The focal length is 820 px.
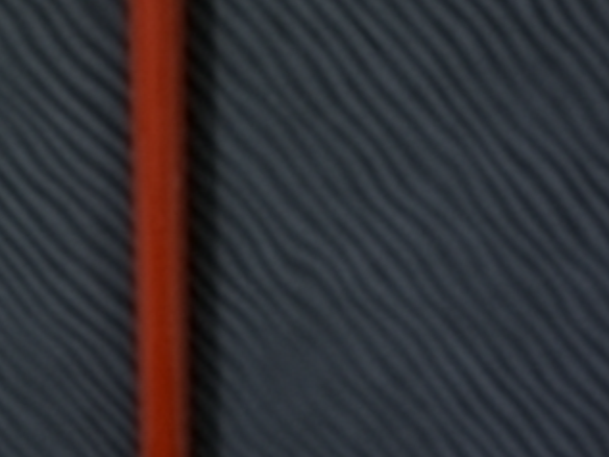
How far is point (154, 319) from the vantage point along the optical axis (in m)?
0.12

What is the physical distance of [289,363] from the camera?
13.0cm

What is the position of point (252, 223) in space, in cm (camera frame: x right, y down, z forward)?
(-0.8, -0.1, 12.5)

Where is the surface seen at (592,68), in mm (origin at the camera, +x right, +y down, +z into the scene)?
(42, -23, 127)

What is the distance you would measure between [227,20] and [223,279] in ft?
0.13

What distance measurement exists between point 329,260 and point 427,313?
18 millimetres

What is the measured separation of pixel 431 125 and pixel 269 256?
0.102ft

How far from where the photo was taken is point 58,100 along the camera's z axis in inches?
4.61

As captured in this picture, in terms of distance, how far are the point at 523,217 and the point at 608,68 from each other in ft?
0.08

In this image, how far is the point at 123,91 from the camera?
0.388 ft

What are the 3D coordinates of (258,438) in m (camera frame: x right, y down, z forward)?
(-0.008, 0.034, 0.132)

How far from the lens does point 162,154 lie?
113 millimetres

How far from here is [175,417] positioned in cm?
12.1

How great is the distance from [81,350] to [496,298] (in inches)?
2.59

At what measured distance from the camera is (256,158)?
0.12m

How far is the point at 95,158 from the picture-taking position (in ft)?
0.39

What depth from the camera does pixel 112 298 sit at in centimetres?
12.4
